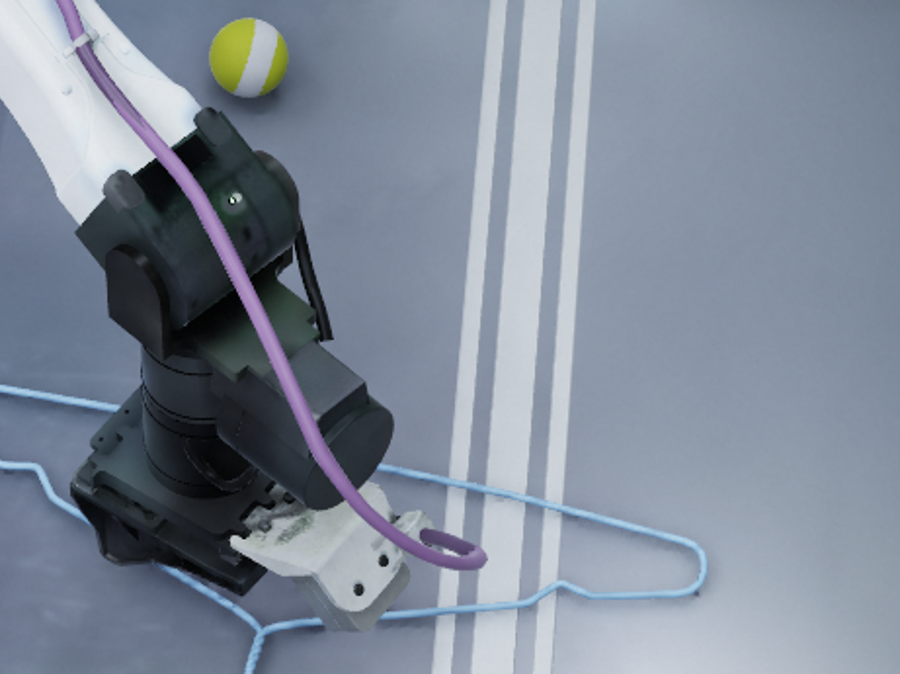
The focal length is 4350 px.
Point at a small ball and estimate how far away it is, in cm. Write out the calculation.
Position in the image: (252, 53)
Opposite edges: (220, 29), (277, 85)
Span in pixels = √((277 - 220)² + (85 - 29)²) = 80 px
Real span ≈ 4.2 cm
Distance = focal length · real span / span in pixels = 4350 · 4.2 / 80 = 228.4 cm
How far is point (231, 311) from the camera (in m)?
1.919
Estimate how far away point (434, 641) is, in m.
2.119
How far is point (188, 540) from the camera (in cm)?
202.7
